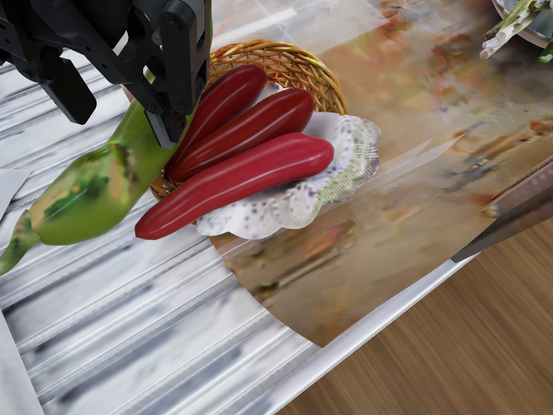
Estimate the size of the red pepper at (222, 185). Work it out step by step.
Real size ≈ 15.3 cm
Endpoints: (138, 220), (330, 142)
Size in pixels = √((330 − 138)² + (220 − 142)²) = 207 px
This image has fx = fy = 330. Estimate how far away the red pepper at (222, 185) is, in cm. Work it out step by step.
Distance = focal length × real size / size in pixels = 330 × 15.3 / 207 = 24.4 cm
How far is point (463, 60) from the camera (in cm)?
38.6
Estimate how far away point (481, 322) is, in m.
0.997
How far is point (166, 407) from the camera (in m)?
0.230
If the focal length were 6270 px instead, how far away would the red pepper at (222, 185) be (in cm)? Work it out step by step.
Distance = focal length × real size / size in pixels = 6270 × 15.3 / 207 = 463.4 cm
